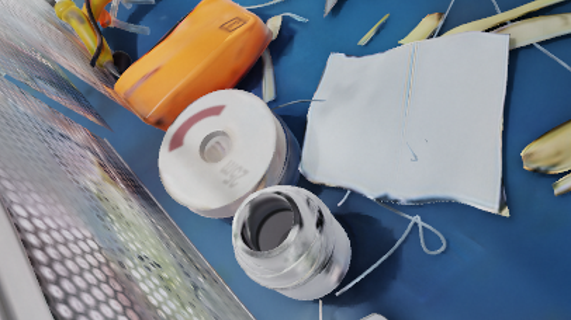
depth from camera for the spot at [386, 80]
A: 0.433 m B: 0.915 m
A
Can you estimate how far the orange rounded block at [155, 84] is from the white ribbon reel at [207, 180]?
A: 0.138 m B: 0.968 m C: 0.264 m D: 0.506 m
A
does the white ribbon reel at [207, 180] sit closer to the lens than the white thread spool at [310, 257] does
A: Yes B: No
B
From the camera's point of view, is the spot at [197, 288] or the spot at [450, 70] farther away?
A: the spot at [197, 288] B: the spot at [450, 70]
B
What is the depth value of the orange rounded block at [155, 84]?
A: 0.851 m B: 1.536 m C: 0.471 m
C
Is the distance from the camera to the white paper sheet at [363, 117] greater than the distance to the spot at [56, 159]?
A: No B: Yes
B
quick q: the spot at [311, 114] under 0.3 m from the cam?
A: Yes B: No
B
